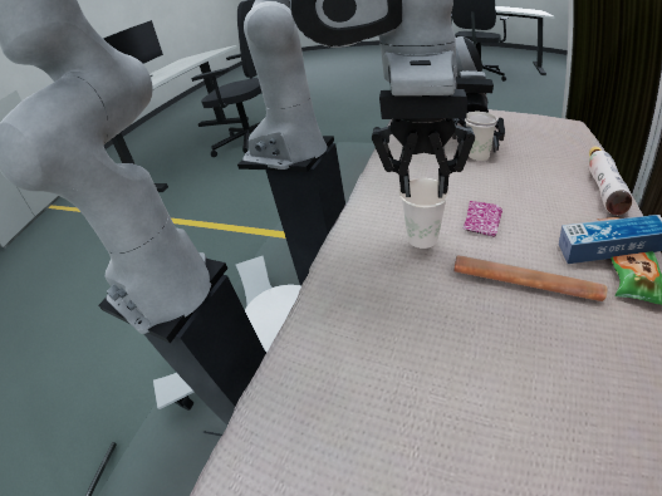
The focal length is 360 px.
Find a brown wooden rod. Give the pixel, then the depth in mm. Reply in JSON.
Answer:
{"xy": [500, 271], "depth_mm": 478}

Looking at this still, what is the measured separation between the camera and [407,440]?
1.142 ft

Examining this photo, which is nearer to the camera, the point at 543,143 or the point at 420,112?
the point at 420,112

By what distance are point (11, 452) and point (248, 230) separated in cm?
164.0

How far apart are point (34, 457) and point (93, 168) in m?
1.453

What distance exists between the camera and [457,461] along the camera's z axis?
1.044 ft

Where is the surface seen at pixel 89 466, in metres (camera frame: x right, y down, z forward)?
(-0.867, 0.793, 0.929)

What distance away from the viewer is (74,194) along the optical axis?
35.3cm

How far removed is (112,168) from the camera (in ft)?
1.219

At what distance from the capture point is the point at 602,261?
0.481 metres

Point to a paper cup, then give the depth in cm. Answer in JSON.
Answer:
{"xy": [417, 224], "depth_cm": 50.8}

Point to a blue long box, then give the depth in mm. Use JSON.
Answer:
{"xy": [593, 241], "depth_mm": 456}

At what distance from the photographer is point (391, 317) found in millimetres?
481

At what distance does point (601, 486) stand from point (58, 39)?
774 millimetres

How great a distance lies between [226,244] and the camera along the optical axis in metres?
1.792

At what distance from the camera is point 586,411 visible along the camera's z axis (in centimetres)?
32.0

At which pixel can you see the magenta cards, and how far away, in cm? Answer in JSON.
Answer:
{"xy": [488, 214], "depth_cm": 60.1}

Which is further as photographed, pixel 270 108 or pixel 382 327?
pixel 270 108

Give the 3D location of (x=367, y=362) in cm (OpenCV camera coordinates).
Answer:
(4.6, 14.2, 43.3)

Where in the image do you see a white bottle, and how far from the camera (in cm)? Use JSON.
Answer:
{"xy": [604, 171], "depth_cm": 57.9}

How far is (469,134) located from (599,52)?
1075 mm

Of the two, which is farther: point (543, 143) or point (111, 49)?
point (543, 143)
